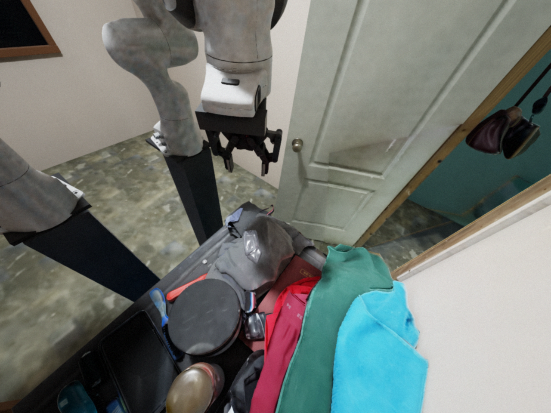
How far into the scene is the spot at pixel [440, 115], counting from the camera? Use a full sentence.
The distance between the lens and the spot at pixel [440, 115] is 88.7 centimeters.
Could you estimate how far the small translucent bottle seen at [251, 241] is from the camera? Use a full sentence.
From the viewpoint of this photo, the small translucent bottle seen at [251, 241] is 45.0 centimeters away.
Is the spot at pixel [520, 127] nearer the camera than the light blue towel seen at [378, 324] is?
no
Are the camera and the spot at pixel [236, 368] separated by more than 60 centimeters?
no
